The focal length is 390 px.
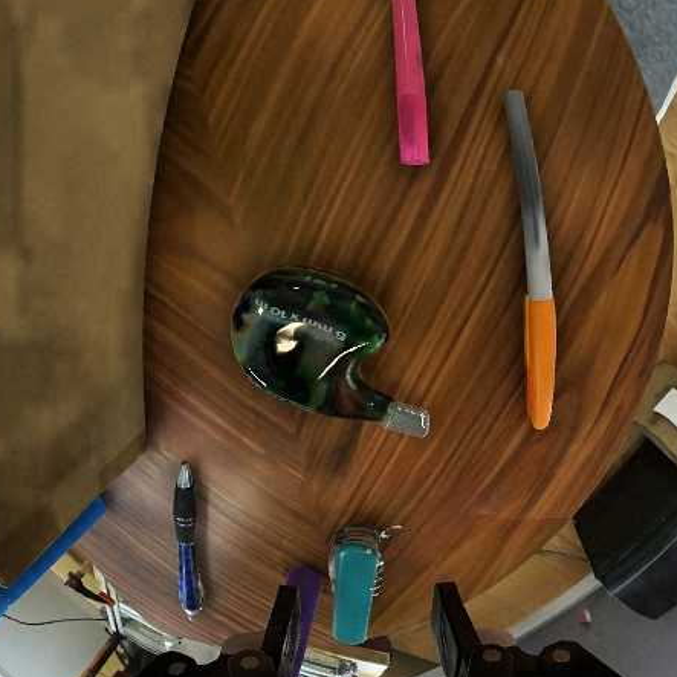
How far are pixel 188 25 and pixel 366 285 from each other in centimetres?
13.8

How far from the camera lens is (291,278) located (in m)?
0.126

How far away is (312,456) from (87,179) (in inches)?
5.44

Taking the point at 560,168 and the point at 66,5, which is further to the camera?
the point at 560,168

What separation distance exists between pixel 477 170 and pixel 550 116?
38 mm

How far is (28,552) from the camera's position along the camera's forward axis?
0.299 ft

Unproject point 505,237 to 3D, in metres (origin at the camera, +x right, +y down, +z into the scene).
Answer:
(0.060, -0.036, 0.128)

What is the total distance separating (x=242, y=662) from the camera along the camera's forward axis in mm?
76

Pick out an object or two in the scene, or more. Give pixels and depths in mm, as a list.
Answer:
- blue pen (191, 587): 190 mm

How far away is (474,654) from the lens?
0.076 metres

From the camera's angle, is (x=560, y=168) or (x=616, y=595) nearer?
(x=560, y=168)

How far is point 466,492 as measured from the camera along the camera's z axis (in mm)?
157

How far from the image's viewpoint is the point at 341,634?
174 millimetres

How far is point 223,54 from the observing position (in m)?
0.123

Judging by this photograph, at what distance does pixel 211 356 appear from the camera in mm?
158

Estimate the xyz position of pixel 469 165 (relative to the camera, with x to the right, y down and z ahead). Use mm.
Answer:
(46, -61, 123)

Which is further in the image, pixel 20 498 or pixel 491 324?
pixel 491 324
